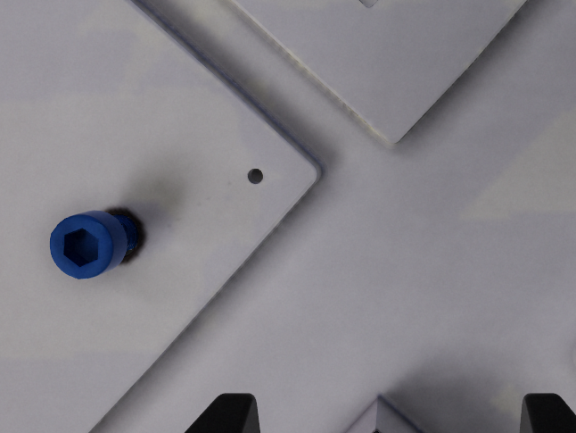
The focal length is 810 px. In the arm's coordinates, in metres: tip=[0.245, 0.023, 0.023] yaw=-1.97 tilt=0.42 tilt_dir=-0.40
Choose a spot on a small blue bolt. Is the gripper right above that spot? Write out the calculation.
Small blue bolt: pixel (82, 258)
Spot straight below the gripper: (398, 278)
Error right in the picture ≈ -0.063 m
Error up in the picture ≈ 0.009 m
Picture right, in the arm's axes = (cos(yaw), sin(yaw)) = (cos(-1.97), sin(-1.97)) = (-0.389, -0.921)
Picture up, in the arm's axes = (-sin(yaw), cos(yaw)) = (0.921, -0.389)
Move = error right × picture right + error up × picture up = -0.063 × (-0.389, -0.921) + 0.009 × (0.921, -0.389) = (0.033, 0.055) m
Goal = tip + move = (0.245, 0.023) + (0.033, 0.055) = (0.278, 0.078) m
Distance to move = √(0.033² + 0.055²) = 0.064 m
Lined up (within 0.02 m)? 0.064 ≥ 0.02, so no
